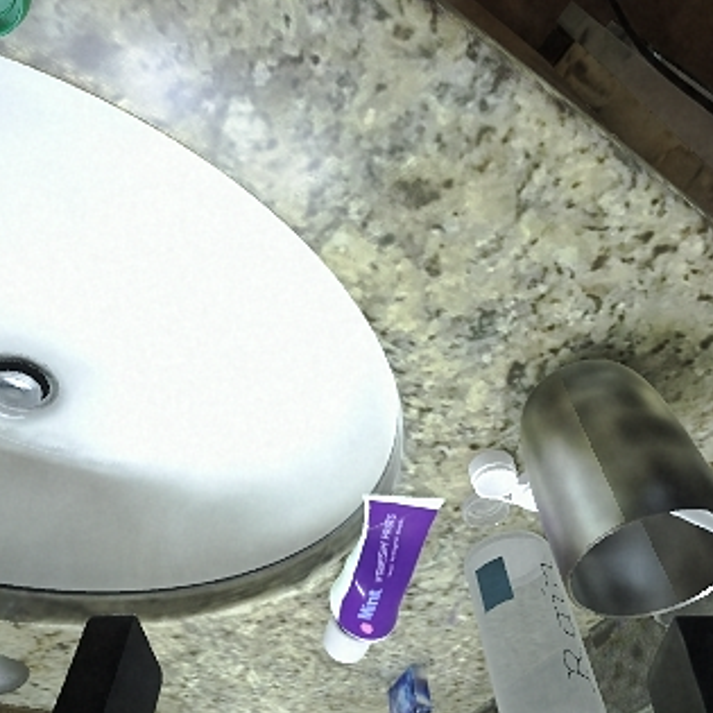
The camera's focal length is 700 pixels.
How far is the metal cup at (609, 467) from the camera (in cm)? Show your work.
True size: about 12.7 cm
Endpoints: (560, 368), (678, 606)
Apparent size = sqrt((678 - 560)^2 + (606 - 368)^2) = 266 px
Distance = focal length * true size / apparent size = 700 * 12.7 / 266 = 33.4 cm
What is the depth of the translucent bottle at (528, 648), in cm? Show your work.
True size: about 5.6 cm
Endpoints: (487, 659), (580, 636)
Apparent size = sqrt((580 - 487)^2 + (659 - 636)^2) = 96 px
Distance = focal length * true size / apparent size = 700 * 5.6 / 96 = 40.8 cm
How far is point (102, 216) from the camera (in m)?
0.440
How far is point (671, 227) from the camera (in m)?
0.324
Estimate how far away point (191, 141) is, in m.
0.271
